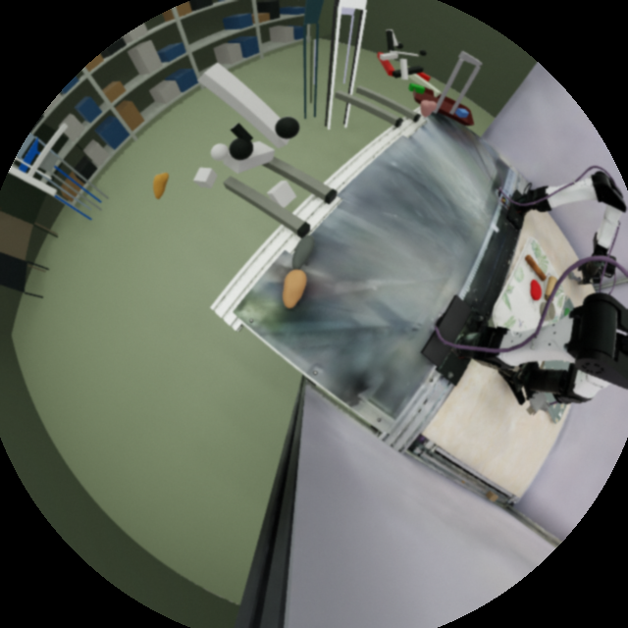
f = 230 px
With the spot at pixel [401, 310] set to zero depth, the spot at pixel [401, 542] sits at -419 millimeters.
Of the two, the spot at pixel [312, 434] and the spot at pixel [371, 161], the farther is the spot at pixel [371, 161].
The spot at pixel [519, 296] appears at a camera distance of 538 millimeters.
